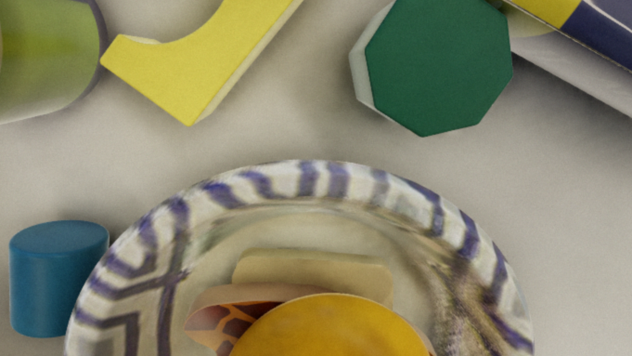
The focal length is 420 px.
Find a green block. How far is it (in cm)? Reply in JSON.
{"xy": [415, 52], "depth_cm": 10.8}
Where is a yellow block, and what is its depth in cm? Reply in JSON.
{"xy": [193, 77], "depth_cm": 11.5}
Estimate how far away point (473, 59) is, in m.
0.109
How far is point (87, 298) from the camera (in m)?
0.119
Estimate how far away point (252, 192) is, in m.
0.115
